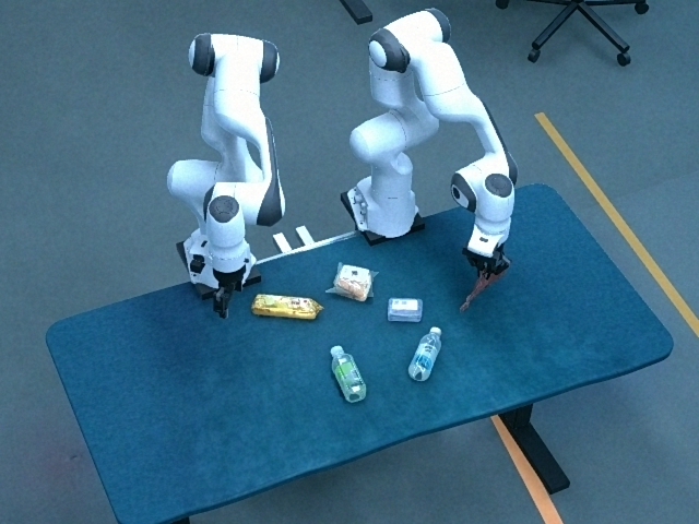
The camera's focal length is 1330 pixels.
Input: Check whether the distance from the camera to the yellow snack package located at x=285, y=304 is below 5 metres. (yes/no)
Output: yes
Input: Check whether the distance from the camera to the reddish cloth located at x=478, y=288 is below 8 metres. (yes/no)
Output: yes
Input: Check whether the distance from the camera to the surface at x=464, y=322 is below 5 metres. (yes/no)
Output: yes
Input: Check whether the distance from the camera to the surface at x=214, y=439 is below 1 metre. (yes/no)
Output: no
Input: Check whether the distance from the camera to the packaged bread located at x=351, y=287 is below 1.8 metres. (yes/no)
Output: no
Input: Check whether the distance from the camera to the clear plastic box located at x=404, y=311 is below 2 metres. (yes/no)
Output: no
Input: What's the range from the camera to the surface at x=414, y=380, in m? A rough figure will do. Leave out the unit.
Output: 3.4
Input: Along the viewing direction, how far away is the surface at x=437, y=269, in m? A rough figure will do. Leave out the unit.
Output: 3.7
